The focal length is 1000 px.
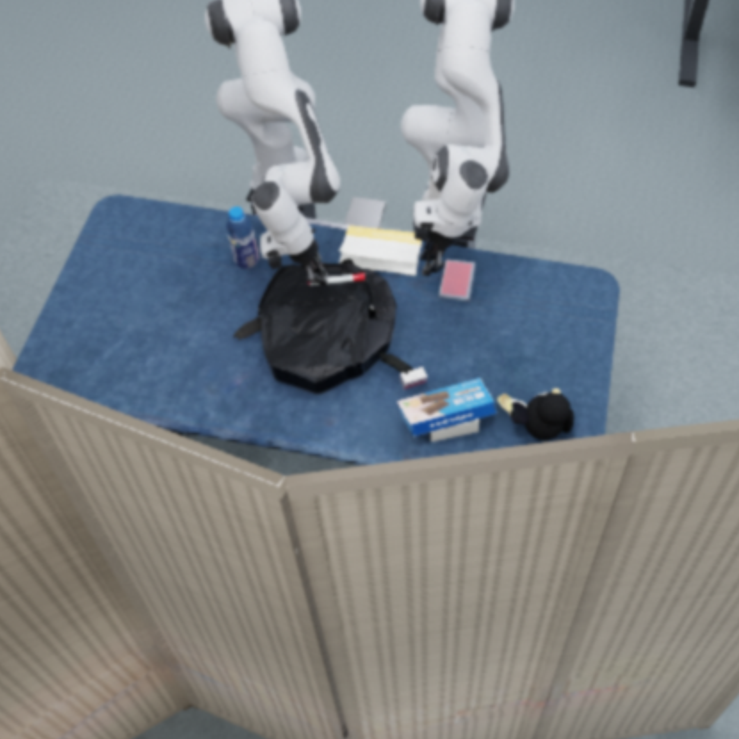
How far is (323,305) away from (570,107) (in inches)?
80.69

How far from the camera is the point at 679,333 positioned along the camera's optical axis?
3495 mm

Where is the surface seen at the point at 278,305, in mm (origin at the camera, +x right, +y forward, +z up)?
(-234, 2606, 166)

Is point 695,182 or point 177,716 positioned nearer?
point 177,716

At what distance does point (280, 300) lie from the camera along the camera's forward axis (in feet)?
8.647

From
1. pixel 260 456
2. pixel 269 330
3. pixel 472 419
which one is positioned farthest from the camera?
pixel 260 456

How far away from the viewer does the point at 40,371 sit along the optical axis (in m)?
2.617

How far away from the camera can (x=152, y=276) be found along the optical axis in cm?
277.8

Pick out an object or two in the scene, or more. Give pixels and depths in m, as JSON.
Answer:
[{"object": "blue cookie box", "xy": [447, 405], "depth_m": 2.389}, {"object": "black backpack", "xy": [310, 357], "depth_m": 2.514}]

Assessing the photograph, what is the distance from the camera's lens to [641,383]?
11.108ft

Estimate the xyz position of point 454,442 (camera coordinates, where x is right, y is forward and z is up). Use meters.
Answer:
(0.209, 2.441, -0.178)

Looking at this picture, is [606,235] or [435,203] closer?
[435,203]

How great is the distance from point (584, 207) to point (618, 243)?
0.699 ft

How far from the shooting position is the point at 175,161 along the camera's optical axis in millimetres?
4081

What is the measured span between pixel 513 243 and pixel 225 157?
1227 mm

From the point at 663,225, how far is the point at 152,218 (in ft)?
6.406

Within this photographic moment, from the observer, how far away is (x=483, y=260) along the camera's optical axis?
2759 mm

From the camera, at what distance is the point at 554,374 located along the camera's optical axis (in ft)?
8.326
